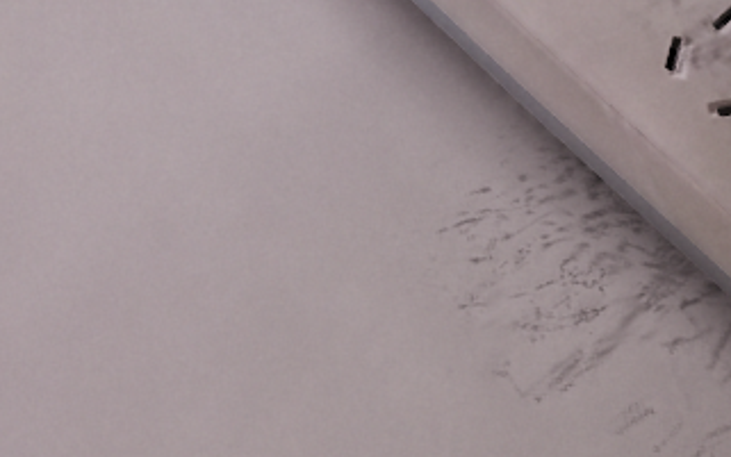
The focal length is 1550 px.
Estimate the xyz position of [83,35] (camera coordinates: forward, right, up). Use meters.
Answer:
(0.344, -0.063, 0.043)

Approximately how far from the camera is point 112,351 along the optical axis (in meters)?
0.315

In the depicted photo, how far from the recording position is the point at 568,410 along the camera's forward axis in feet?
1.023

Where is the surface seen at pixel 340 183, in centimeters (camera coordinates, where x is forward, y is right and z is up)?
(33.1, -0.5, 1.0)

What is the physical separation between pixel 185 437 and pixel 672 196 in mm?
108

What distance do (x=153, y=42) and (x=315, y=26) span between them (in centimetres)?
3.6

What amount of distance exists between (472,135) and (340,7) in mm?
43

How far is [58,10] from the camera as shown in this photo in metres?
0.346

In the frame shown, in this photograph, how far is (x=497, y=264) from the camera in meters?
0.324

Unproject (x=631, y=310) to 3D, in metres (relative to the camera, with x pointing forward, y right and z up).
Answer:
(0.321, 0.055, -0.017)

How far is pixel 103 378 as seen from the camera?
1.024 feet

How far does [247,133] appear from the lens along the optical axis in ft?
1.100

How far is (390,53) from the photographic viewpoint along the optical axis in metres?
0.344

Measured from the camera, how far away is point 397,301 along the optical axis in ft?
1.051

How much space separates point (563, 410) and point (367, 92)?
82 mm

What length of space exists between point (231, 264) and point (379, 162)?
0.039 metres

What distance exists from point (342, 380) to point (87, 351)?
52 mm

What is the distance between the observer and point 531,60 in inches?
12.35
